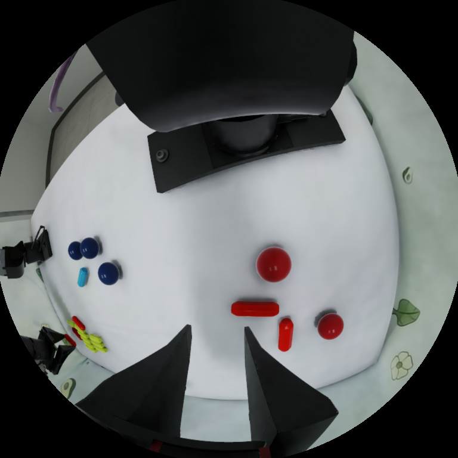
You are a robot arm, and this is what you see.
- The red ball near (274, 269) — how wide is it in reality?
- 3.2 centimetres
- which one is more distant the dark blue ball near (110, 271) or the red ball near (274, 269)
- the dark blue ball
